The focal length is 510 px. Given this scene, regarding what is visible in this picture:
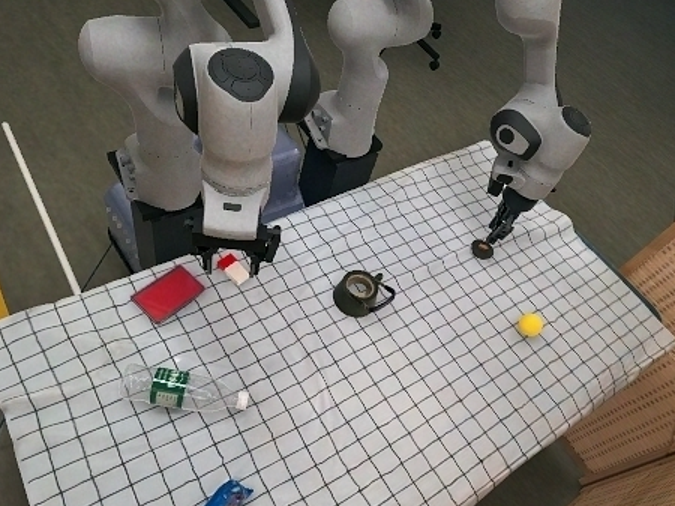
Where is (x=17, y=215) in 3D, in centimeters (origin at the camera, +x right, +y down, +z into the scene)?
(-119.2, -13.7, 191.9)

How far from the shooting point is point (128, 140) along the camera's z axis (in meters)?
1.141

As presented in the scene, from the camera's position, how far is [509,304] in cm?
121.4

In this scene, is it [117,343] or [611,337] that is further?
[611,337]

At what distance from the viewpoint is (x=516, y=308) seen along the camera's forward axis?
1.211 meters

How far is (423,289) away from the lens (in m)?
1.181

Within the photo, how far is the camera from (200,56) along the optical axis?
0.597 meters

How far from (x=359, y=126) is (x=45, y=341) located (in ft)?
2.800

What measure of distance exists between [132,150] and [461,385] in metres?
0.846

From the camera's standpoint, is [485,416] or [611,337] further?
[611,337]

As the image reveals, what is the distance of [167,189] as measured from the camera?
3.613 feet

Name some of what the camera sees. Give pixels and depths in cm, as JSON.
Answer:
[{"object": "red flat box", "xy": [171, 290], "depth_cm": 101.7}, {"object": "clear plastic bottle", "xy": [162, 380], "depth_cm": 85.2}, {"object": "dark green kettle", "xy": [368, 302], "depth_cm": 106.5}]

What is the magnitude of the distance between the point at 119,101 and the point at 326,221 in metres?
1.647

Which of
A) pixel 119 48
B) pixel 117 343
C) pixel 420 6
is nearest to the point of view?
pixel 119 48

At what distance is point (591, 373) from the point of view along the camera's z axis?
1146mm

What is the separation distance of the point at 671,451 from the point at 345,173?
3.998 ft

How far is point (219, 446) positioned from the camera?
2.854ft

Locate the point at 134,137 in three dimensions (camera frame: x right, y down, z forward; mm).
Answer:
(-440, -248, 1130)
